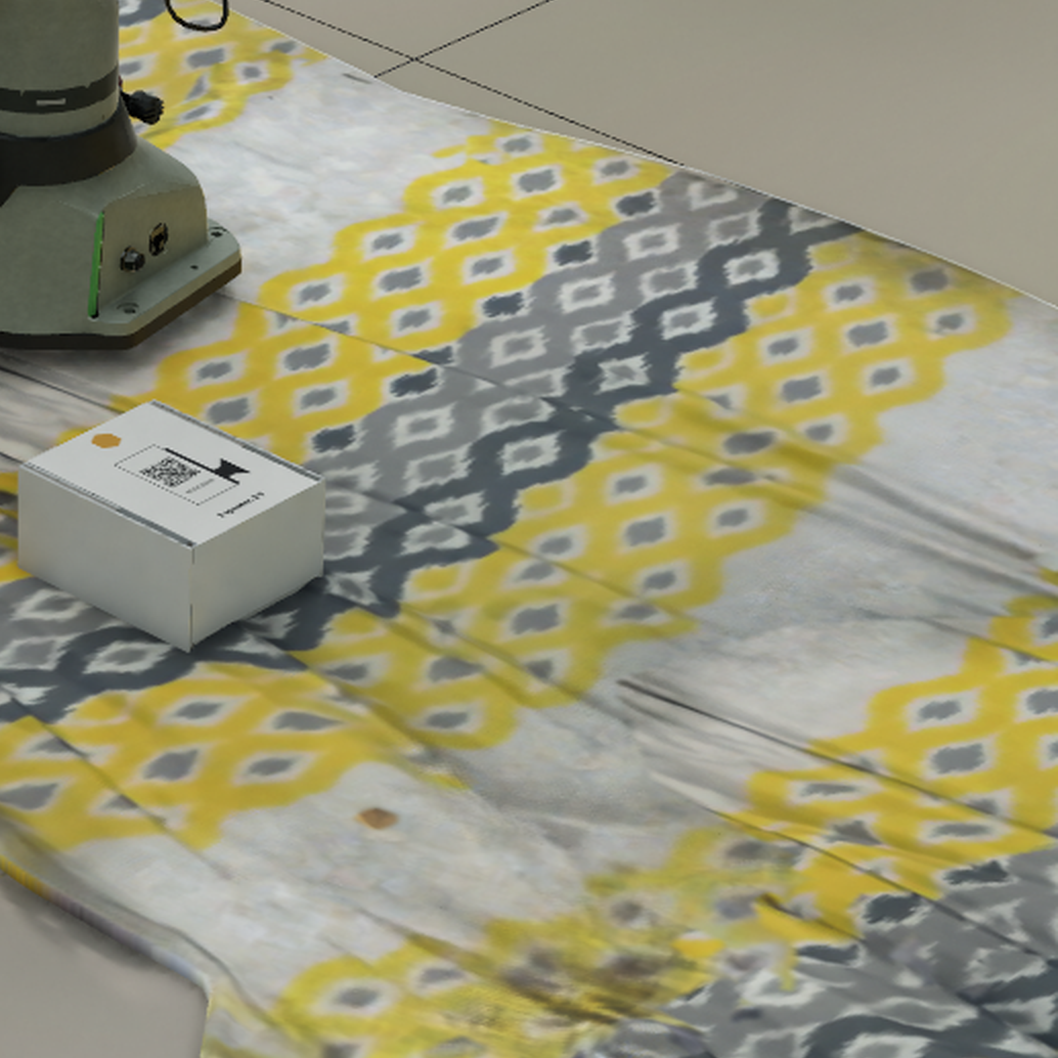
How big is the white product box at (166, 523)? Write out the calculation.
Actual span ≈ 18.7 cm
Edges: (30, 460), (302, 586)
Span in pixels = √((302 - 30)² + (586 - 460)²) = 300 px
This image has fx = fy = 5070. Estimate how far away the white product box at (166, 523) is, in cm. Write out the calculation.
Distance from the camera = focal length · actual span / span in pixels = 5070 · 18.7 / 300 = 316.0 cm
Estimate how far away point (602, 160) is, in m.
3.72
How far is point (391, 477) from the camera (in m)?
3.30
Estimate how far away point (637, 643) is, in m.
3.11
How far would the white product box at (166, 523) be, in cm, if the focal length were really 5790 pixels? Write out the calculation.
Distance from the camera = focal length · actual span / span in pixels = 5790 · 18.7 / 300 = 360.9 cm
